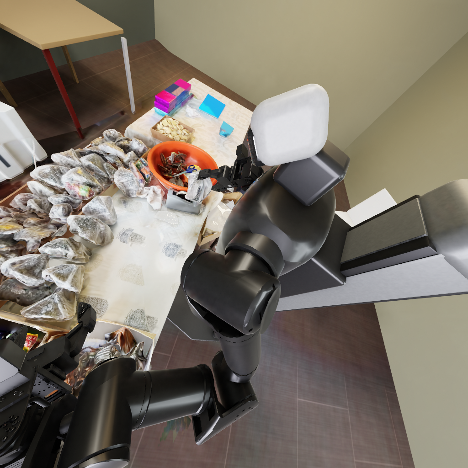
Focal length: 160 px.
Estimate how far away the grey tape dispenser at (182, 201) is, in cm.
83.7
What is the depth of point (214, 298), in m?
0.213
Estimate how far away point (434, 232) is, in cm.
21.1
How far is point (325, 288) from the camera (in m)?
0.335
